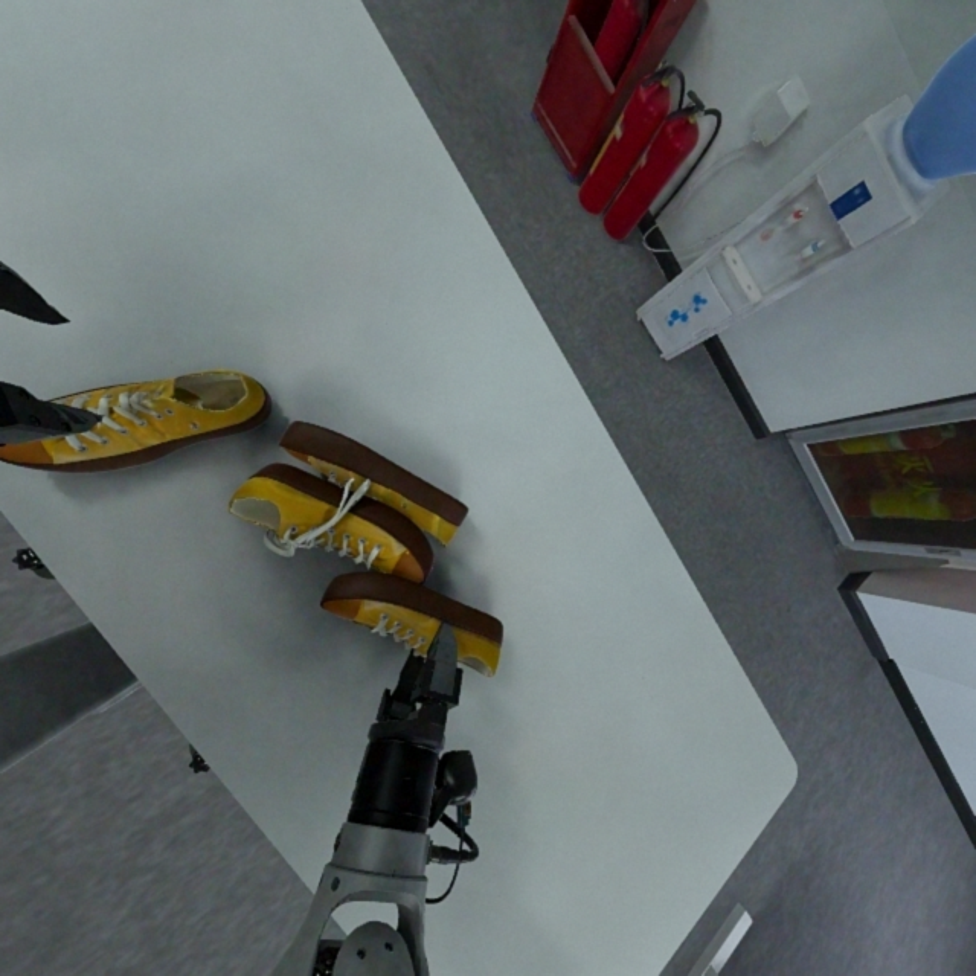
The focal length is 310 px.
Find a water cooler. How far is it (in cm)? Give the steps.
Location: (789, 250)
Edge pixels: (765, 202), (823, 272)
Apparent span = sqrt((823 - 765)^2 + (272 - 202)^2) = 91 px
Physical span: about 27.9 cm
Distance from the camera = focal length * physical span / apparent span = 310 * 27.9 / 91 = 95.0 cm
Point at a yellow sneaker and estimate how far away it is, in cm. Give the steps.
Location: (415, 627)
Edge pixels: (331, 581), (500, 656)
Apparent span = sqrt((500 - 331)^2 + (656 - 581)^2) = 185 px
Physical span: about 22.5 cm
Distance from the camera = focal length * physical span / apparent span = 310 * 22.5 / 185 = 37.7 cm
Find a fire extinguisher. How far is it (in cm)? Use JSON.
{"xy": [622, 214], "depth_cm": 138.1}
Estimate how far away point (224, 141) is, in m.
0.407
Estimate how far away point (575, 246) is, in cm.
143.5
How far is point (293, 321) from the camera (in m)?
0.417
